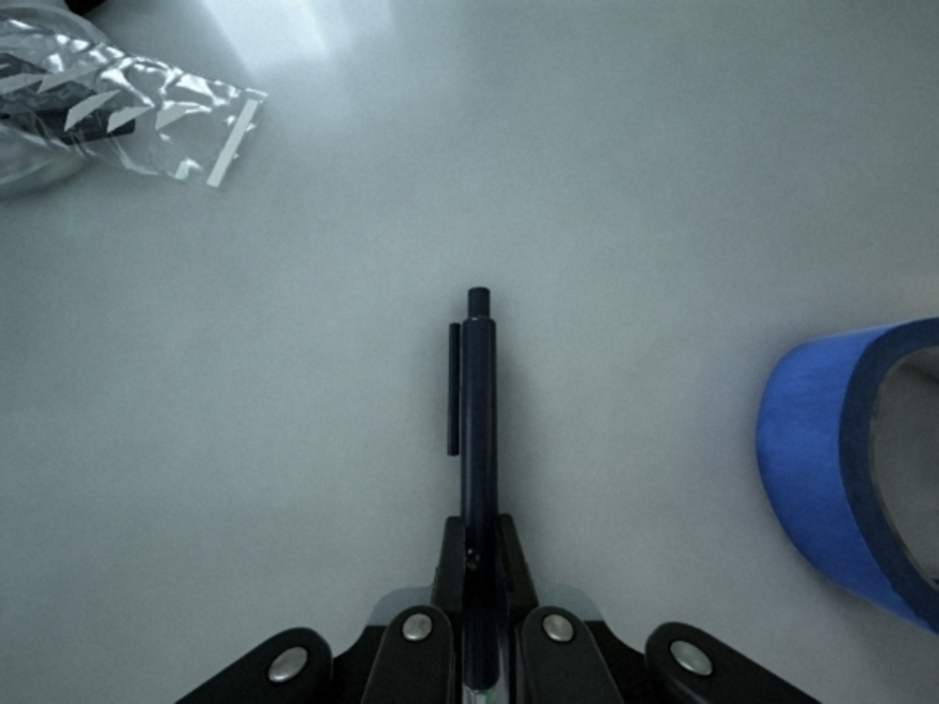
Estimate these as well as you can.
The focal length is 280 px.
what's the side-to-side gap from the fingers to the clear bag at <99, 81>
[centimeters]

15.2 cm left

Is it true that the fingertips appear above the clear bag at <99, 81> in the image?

no

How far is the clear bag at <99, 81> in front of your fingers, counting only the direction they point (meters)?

0.012 m

